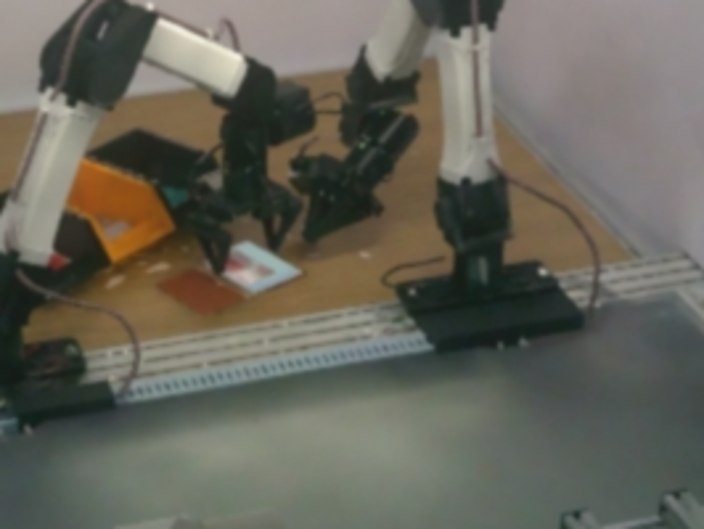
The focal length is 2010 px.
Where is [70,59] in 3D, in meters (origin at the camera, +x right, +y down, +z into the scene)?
(-0.313, -0.228, 2.226)

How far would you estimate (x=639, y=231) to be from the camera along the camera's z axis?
109.63 inches

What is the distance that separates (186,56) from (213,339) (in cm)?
35.4

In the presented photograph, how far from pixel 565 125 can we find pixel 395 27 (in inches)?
20.55

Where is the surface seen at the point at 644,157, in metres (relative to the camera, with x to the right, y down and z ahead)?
(0.396, -0.145, 2.735)

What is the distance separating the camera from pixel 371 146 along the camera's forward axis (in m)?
2.610

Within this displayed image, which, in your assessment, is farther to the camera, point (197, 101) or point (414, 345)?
point (197, 101)

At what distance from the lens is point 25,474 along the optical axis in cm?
220.4

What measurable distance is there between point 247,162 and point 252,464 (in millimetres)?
434

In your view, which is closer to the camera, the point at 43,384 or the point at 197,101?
the point at 43,384

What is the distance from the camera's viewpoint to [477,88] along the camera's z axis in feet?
7.913

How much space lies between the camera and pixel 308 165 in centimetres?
265.6

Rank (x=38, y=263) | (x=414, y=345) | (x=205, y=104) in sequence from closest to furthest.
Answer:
(x=38, y=263) < (x=414, y=345) < (x=205, y=104)

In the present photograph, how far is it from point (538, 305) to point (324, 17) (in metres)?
0.830

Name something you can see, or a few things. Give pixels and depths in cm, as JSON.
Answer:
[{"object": "brown card holder", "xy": [202, 281], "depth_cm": 257.3}, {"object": "yellow bin", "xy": [109, 199], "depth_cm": 269.4}]

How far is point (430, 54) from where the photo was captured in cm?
324.7

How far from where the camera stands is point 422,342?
2457 millimetres

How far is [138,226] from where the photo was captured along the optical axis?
2618 millimetres
